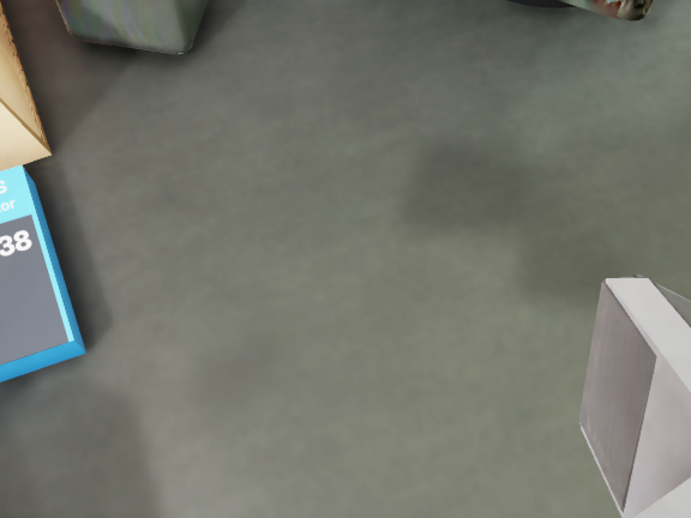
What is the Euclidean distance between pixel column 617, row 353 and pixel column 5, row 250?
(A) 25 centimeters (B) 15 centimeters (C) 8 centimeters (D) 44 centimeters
A
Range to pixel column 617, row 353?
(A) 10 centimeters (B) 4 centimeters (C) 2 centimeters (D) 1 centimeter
A
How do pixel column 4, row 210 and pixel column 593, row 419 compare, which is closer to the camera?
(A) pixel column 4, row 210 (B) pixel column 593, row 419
B
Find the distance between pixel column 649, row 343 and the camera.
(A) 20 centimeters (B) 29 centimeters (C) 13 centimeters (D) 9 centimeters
D
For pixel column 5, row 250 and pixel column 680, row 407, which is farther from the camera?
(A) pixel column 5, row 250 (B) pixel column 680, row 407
A
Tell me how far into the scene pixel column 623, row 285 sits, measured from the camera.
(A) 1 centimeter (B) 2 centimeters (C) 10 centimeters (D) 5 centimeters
C
